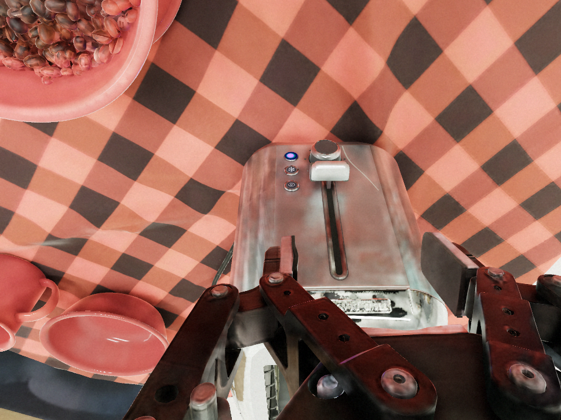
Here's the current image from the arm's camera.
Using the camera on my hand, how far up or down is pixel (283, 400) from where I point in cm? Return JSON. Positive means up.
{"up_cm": -20.5}
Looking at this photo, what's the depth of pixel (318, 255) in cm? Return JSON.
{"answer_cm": 21.8}
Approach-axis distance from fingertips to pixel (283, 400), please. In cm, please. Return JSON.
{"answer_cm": 9.8}
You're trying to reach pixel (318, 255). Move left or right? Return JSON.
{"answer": "left"}
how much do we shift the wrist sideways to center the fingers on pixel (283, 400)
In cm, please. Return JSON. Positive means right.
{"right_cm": -4.0}
